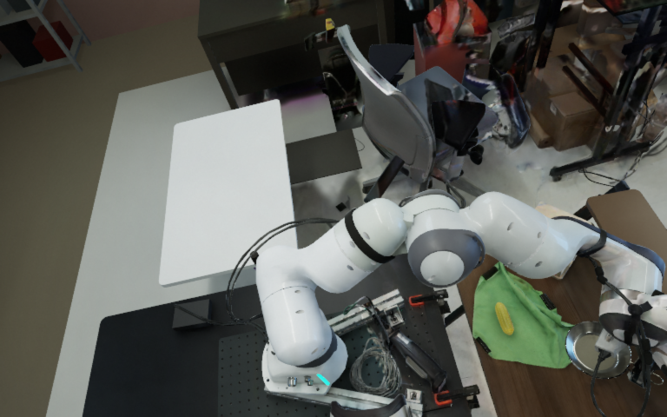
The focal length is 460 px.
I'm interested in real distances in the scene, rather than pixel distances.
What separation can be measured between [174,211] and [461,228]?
4.161 feet

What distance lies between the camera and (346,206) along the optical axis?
8.256 feet

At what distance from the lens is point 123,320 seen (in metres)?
1.468

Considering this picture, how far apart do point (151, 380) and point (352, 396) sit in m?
0.595

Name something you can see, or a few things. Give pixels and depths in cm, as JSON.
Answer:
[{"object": "yellow corn toy", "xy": [502, 309], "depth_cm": 126.9}]

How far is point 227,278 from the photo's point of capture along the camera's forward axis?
2.373 meters

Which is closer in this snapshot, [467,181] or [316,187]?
[467,181]

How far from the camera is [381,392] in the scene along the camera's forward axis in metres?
1.168

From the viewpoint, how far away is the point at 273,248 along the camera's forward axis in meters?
0.964

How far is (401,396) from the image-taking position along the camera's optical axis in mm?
1002

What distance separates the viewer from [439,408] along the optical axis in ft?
3.720

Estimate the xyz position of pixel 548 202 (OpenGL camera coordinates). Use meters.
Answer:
(1.065, 0.028, -2.302)

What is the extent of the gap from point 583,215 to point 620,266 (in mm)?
604

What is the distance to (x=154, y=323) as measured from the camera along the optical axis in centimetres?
143.9

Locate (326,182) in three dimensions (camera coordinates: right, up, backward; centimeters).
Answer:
(-3.7, 14.6, -264.3)

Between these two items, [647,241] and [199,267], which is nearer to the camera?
[647,241]

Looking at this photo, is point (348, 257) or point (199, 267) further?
point (199, 267)

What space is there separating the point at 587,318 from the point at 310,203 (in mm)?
1585
